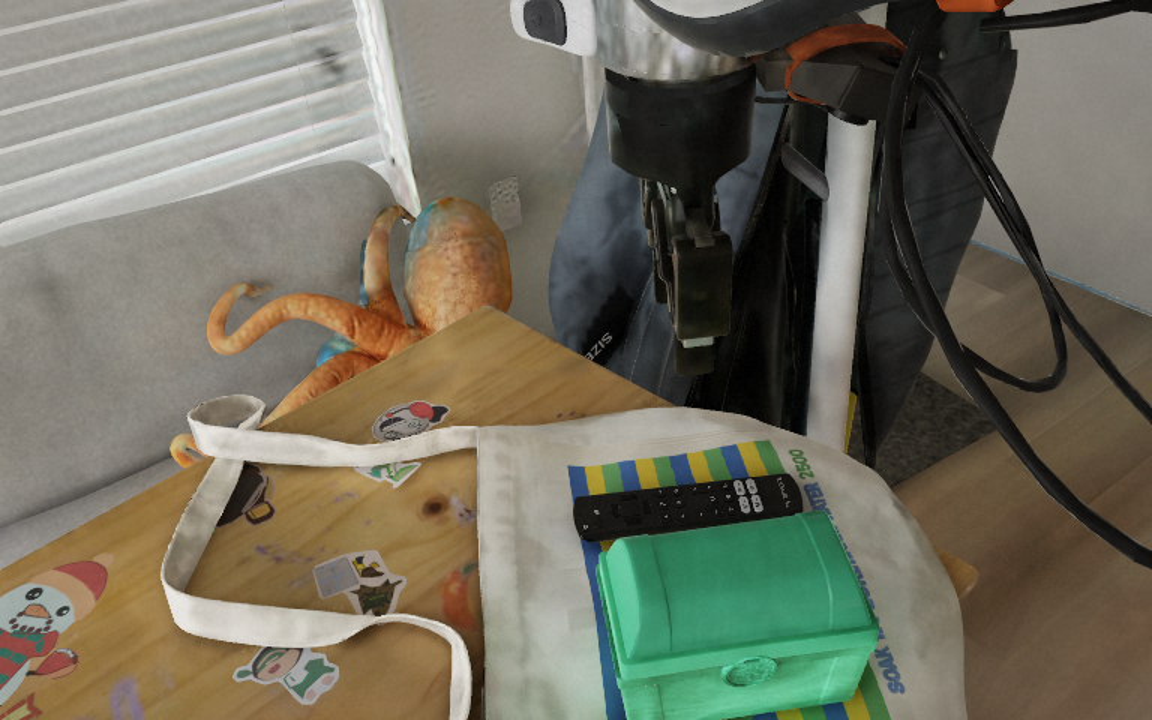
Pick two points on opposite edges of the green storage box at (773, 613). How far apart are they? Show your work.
Actual size ≈ 13.3 cm
Endpoints: (609, 637), (868, 600)
Size in pixels = sqrt((868 - 609)^2 + (637 - 600)^2) = 262 px
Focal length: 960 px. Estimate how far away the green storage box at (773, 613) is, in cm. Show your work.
Depth = focal length * actual size / size in pixels = 960 * 13.3 / 262 = 48.7 cm
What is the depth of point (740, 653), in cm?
48.8
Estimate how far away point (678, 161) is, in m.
0.466
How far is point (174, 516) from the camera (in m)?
0.713
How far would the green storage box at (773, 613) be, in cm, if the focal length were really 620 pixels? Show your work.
Depth = focal length * actual size / size in pixels = 620 * 13.3 / 262 = 31.5 cm
